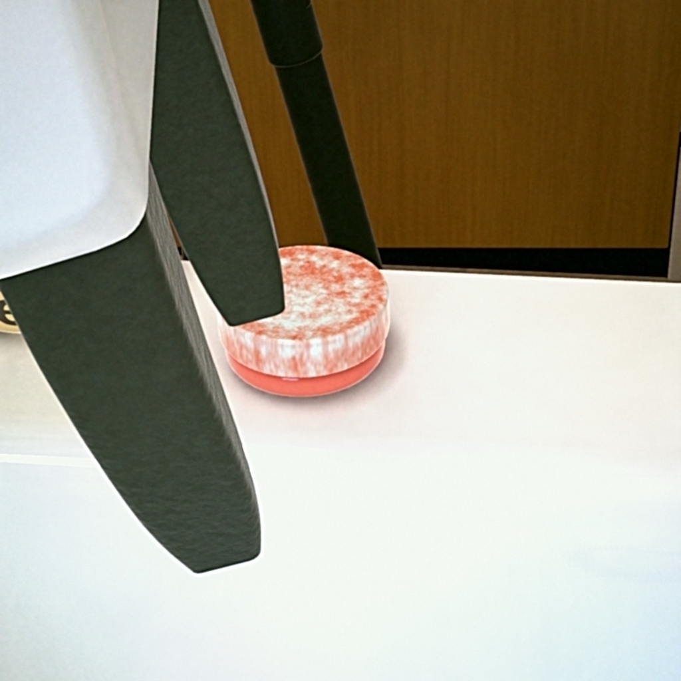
Input: Could you figure out which of the surface at (417, 308) and the surface at (371, 66) is farther away?
[A] the surface at (417, 308)
[B] the surface at (371, 66)
Output: [B]
Input: Could you figure out which of the surface at (382, 396) and the surface at (463, 190) is farther away?
[A] the surface at (382, 396)
[B] the surface at (463, 190)
Output: [B]
Input: Could you figure out which of the surface at (423, 11) and the surface at (141, 672) is farther away?
[A] the surface at (141, 672)
[B] the surface at (423, 11)
Output: [B]
Input: Need depth of the surface at (381, 280) from the camera.
[A] 480 millimetres
[B] 738 millimetres
Output: [A]
